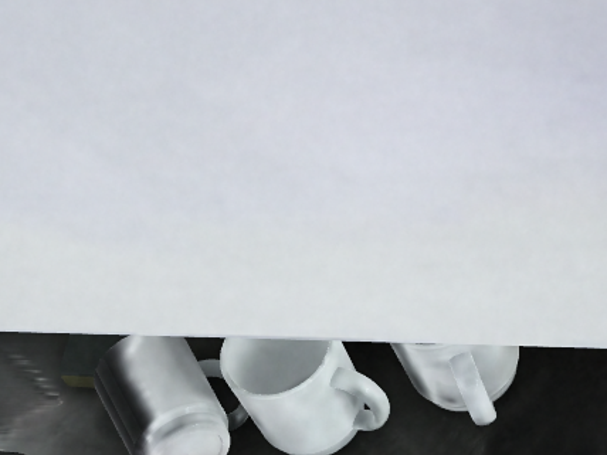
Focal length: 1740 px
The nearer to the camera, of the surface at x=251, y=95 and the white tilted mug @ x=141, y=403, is the surface at x=251, y=95.
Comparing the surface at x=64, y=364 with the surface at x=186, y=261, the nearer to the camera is the surface at x=186, y=261.
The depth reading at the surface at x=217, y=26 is 52.0 cm.
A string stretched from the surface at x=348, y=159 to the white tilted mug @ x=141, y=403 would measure 63.5 cm.
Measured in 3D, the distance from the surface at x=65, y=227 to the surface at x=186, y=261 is 4.6 cm.
